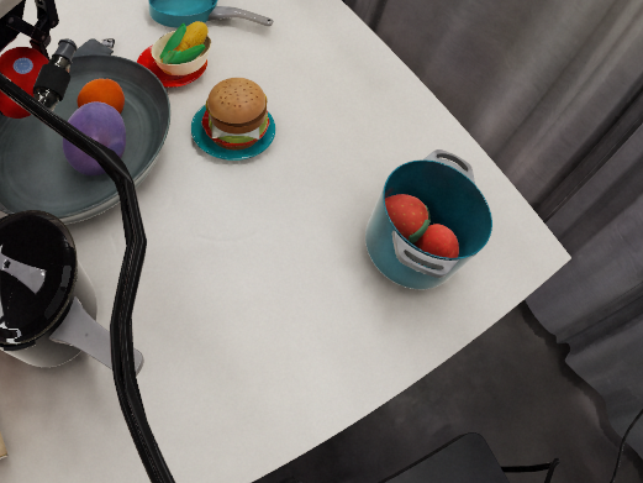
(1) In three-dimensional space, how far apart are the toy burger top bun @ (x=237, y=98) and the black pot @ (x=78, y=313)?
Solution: approx. 26.8 cm
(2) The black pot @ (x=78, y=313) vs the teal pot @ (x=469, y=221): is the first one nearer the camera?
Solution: yep
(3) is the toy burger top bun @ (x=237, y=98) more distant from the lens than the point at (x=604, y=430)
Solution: nope
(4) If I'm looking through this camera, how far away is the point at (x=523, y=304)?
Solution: approx. 135.2 cm
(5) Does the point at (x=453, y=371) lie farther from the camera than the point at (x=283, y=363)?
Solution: yep
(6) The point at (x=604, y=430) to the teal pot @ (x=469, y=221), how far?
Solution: approx. 127.4 cm
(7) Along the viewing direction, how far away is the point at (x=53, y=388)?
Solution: approx. 32.1 cm
